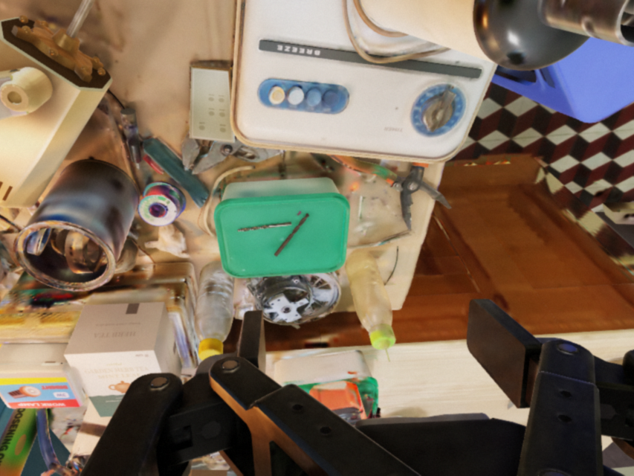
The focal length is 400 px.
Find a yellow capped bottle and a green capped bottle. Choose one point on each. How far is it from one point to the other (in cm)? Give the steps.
Yellow capped bottle: at (217, 297), depth ≈ 56.3 cm
Green capped bottle: at (364, 269), depth ≈ 59.9 cm
Gap across the image ≈ 21.7 cm
Depth gap = 59.9 − 56.3 = 3.6 cm
Straight-line distance = √(gap across the image² + depth gap²) = √(21.7² + 3.6²) = 22.0 cm
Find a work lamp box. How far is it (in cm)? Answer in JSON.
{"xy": [46, 363], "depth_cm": 49.0}
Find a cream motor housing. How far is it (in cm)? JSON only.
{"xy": [24, 140], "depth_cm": 35.7}
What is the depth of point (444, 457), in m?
0.08
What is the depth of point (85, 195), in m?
0.44
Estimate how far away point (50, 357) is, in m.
0.50
